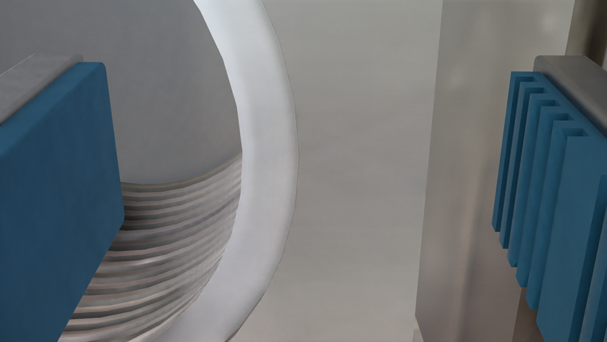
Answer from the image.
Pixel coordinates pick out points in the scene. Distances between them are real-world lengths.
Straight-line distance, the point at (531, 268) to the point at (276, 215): 3.4 centimetres.
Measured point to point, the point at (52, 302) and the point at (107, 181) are 2.0 centimetres apart.
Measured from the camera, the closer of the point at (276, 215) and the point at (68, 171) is the point at (68, 171).
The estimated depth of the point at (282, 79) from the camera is 8.2 centimetres.
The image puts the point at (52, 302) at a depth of 6.5 centimetres.
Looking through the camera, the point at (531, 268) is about 7.0 centimetres away.
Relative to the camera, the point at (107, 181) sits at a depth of 8.2 centimetres.
